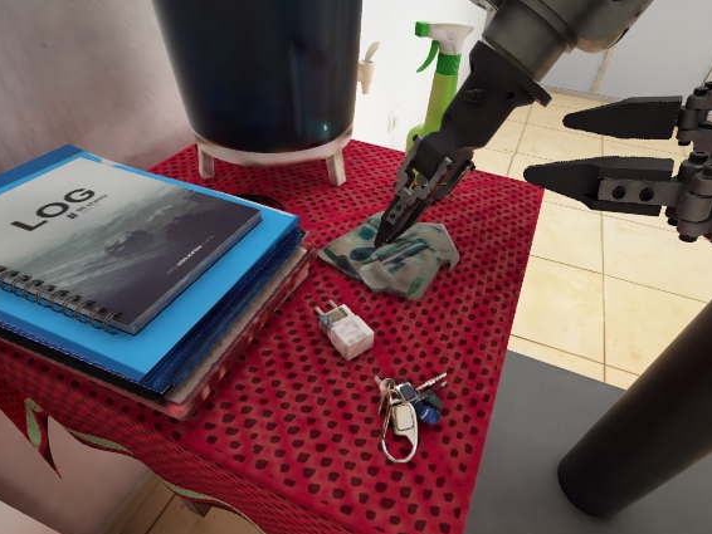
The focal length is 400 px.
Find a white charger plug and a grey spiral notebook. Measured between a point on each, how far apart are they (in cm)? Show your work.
White charger plug: at (351, 346), depth ≈ 37.1 cm
Grey spiral notebook: at (55, 223), depth ≈ 36.2 cm
Gap in the image plane ≈ 29.1 cm
Depth gap = 37.1 - 36.2 = 0.9 cm
Distance = √(gap in the image plane² + depth gap²) = √(29.1² + 0.9²) = 29.1 cm
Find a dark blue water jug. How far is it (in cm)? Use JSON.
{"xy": [257, 94], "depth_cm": 46.9}
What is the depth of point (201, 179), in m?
0.606
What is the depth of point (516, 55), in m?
0.301
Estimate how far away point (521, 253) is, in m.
0.522
